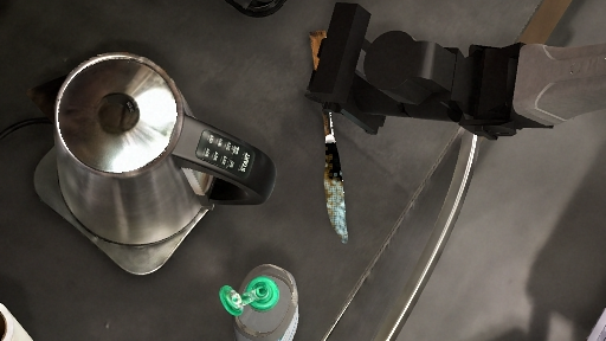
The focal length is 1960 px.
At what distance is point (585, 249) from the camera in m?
2.842

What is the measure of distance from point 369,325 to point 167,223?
0.530m

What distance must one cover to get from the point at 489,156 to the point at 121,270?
1.023 m

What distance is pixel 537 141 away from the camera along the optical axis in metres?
2.879

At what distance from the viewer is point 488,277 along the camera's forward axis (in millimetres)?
2834

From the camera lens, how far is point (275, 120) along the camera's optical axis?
2000 millimetres

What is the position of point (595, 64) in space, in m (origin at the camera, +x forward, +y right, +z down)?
(1.703, 0.254, -0.092)

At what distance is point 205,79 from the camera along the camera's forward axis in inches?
79.16

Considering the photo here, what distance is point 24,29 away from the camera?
6.648 feet

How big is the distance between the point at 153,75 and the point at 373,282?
43.4 centimetres

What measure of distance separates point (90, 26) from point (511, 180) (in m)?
1.004

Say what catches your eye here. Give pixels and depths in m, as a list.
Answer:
- dish soap bottle (256,320): 1.757 m
- power cord (46,121): 1.977 m
- knife (339,204): 1.977 m
- silver electric kettle (101,122): 1.750 m

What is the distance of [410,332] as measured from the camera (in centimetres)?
281.8

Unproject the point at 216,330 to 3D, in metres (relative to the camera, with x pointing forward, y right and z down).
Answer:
(1.951, -0.086, 0.159)

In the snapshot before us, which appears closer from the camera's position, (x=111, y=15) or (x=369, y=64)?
(x=369, y=64)

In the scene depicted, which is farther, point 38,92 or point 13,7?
point 13,7

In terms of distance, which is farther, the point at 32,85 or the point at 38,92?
the point at 32,85

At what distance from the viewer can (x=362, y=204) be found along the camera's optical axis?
1979 mm
